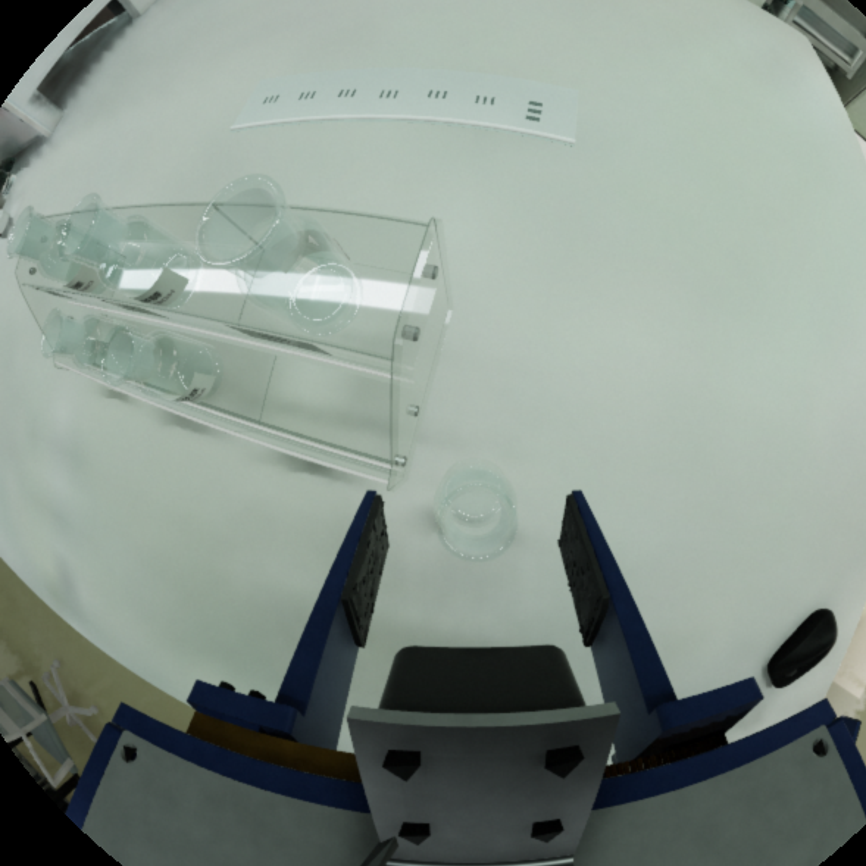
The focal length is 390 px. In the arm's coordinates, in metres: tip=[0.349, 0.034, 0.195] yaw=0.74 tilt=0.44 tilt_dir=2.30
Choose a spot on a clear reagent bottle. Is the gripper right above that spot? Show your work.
Clear reagent bottle: pixel (122, 352)
Where the gripper would land: (471, 483)
Error right in the image ~ -0.211 m
Error up in the image ~ 0.080 m
Image right, in the arm's axes = (cos(yaw), sin(yaw)) = (cos(0.74), sin(0.74)) = (0.738, 0.674)
Image up, in the arm's axes = (-sin(yaw), cos(yaw)) = (-0.674, 0.738)
Move = error right * image right + error up * image up = -0.211 * (0.738, 0.674) + 0.080 * (-0.674, 0.738) = (-0.210, -0.083) m
New position = tip + move = (0.349, 0.034) + (-0.210, -0.083) = (0.139, -0.049) m
Distance to move = sqrt((-0.210)**2 + (-0.083)**2) = 0.226 m
Lined up (within 0.02 m)? 0.226 >= 0.02, so no
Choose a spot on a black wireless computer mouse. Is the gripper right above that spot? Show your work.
Black wireless computer mouse: pixel (791, 653)
Where the gripper would land: (471, 483)
Error right in the image ~ 0.303 m
Error up in the image ~ -0.182 m
Image right, in the arm's axes = (cos(yaw), sin(yaw)) = (cos(0.74), sin(0.74)) = (0.738, 0.674)
Image up, in the arm's axes = (-sin(yaw), cos(yaw)) = (-0.674, 0.738)
Move = error right * image right + error up * image up = 0.303 * (0.738, 0.674) + (-0.182) * (-0.674, 0.738) = (0.346, 0.070) m
New position = tip + move = (0.349, 0.034) + (0.346, 0.070) = (0.695, 0.104) m
Distance to move = sqrt(0.346**2 + 0.070**2) = 0.353 m
Lined up (within 0.02 m)? 0.353 >= 0.02, so no
